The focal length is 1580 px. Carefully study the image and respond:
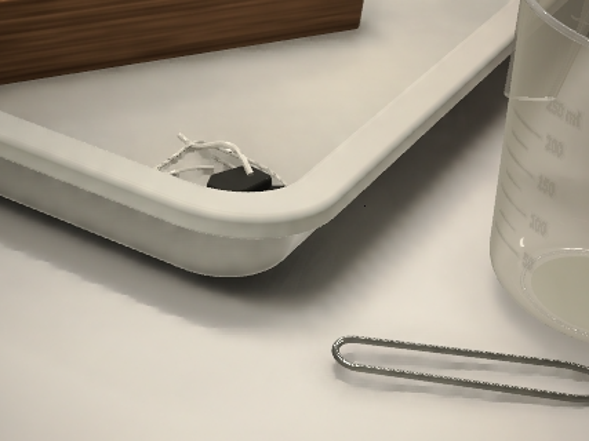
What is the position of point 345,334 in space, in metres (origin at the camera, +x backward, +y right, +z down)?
(-0.402, 0.013, 0.029)

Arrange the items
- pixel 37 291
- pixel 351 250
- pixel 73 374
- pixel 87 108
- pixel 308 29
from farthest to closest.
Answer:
pixel 308 29 > pixel 87 108 > pixel 351 250 > pixel 37 291 > pixel 73 374

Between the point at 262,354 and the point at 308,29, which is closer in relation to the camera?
the point at 262,354

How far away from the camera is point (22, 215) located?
1.412 feet

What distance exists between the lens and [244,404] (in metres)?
0.371

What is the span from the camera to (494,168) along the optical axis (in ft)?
1.621

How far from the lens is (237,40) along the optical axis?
0.531 metres

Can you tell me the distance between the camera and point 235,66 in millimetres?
520

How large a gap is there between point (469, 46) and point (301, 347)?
146 mm

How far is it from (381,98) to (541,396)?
0.157m

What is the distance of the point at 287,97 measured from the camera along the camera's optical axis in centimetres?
50.7

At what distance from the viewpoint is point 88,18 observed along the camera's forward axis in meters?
0.491

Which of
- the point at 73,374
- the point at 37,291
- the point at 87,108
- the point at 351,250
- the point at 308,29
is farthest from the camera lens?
the point at 308,29

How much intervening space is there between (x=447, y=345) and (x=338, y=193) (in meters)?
0.048

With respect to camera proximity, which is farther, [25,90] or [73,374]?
[25,90]

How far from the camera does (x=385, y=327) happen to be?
408 millimetres

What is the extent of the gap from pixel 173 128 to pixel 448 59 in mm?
87

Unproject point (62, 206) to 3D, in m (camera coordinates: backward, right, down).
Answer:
(-0.420, -0.061, -0.004)

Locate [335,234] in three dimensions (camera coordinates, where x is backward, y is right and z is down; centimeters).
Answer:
(-44.5, 1.2, 0.4)

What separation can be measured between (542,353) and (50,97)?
173 millimetres

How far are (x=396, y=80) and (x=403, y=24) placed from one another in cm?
5.0

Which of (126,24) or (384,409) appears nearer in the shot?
(384,409)

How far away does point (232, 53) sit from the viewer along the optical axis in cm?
52.9
